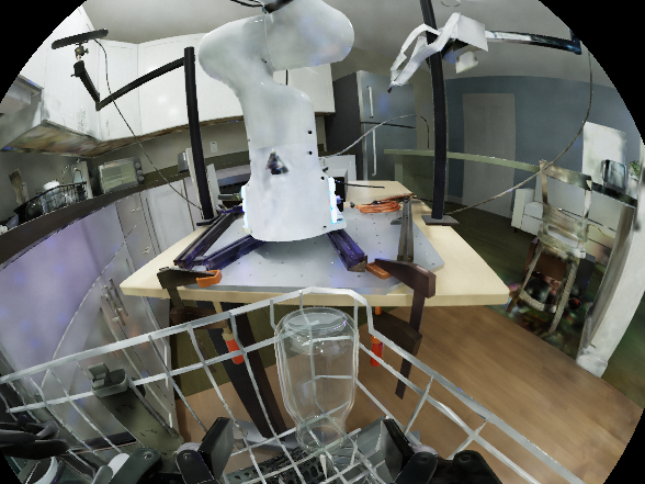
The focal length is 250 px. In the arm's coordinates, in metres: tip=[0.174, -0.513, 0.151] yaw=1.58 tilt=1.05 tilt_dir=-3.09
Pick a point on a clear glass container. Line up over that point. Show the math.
Clear glass container: pixel (317, 341)
Spot straight below the gripper: (322, 483)
Offset right in the picture ≈ 0.008 m (measured parallel to the ground, though from here the point appears left of the landing spot)
Offset up in the picture ≈ 0.063 m
Picture right, in the arm's axes = (cos(yaw), sin(yaw)) = (cos(1.58), sin(1.58)) = (-0.009, 1.000)
Picture up, in the arm's axes = (-sin(yaw), cos(yaw)) = (-1.000, -0.009)
Move = offset right × picture right + offset up × picture up = 0.008 × (-0.009, 1.000) + 0.063 × (-1.000, -0.009) = (-0.063, 0.007) m
New position = tip + move = (0.174, -0.513) + (-0.063, 0.007) = (0.111, -0.506) m
Length of the move = √((-0.063)² + 0.007²) = 0.063 m
Lined up before the move (within 0.02 m)? 0.063 ≥ 0.02, so no
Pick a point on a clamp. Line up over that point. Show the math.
Clamp: pixel (181, 279)
Spot straight below the gripper: (322, 483)
Offset right in the picture ≈ -0.195 m
Offset up in the picture ≈ 0.219 m
Picture right, in the arm's axes = (cos(yaw), sin(yaw)) = (cos(1.58), sin(1.58)) = (-0.009, 1.000)
Picture up, in the arm's axes = (-sin(yaw), cos(yaw)) = (-1.000, -0.009)
Move = offset right × picture right + offset up × picture up = -0.195 × (-0.009, 1.000) + 0.219 × (-1.000, -0.009) = (-0.217, -0.197) m
New position = tip + move = (0.174, -0.513) + (-0.217, -0.197) = (-0.043, -0.710) m
Length of the move = √((-0.217)² + (-0.197)²) = 0.293 m
Lined up before the move (within 0.02 m)? 0.293 ≥ 0.02, so no
